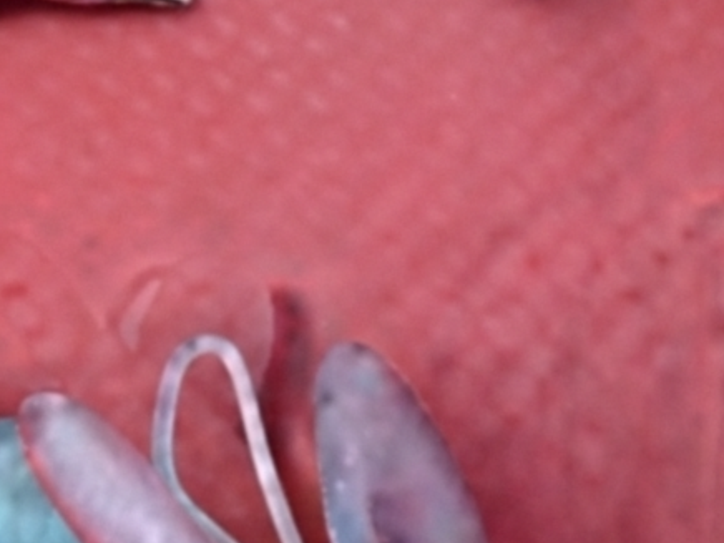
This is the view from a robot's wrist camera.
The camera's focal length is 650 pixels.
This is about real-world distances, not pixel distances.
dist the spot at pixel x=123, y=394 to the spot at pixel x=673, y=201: 11.2 cm
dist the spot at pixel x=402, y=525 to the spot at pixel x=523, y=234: 7.1 cm
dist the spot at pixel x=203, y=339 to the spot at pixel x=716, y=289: 10.1 cm
